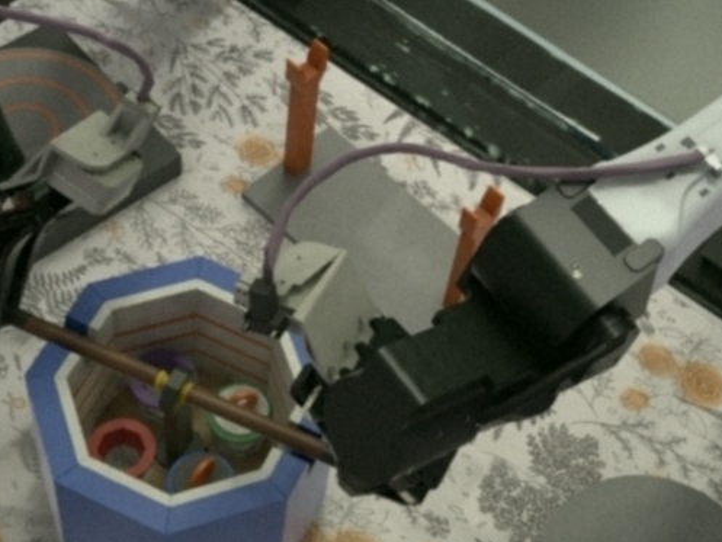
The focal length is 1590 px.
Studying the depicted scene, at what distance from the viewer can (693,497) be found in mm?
1090

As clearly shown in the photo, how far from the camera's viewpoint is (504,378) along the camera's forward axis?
78.8 centimetres

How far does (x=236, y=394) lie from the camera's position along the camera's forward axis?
105.5cm

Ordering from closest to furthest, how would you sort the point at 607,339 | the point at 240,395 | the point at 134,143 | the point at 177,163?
the point at 607,339, the point at 134,143, the point at 240,395, the point at 177,163

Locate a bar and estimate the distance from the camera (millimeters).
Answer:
[134,366], 1016 millimeters

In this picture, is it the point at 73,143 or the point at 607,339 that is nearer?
the point at 607,339

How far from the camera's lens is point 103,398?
110.5 centimetres

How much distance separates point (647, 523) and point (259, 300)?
36.4cm

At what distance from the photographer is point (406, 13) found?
4.540ft

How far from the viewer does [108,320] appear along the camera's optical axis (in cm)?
103.8

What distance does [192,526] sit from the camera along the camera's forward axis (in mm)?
962

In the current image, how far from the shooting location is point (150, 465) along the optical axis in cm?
105.1

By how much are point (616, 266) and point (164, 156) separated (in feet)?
1.851

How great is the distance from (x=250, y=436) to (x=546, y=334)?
34.2 centimetres

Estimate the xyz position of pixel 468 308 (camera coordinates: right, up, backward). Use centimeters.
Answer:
(5.5, -1.9, -81.3)

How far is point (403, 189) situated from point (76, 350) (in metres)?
0.355

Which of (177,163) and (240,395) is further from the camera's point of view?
(177,163)

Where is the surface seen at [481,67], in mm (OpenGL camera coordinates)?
(103, 175, -1360)
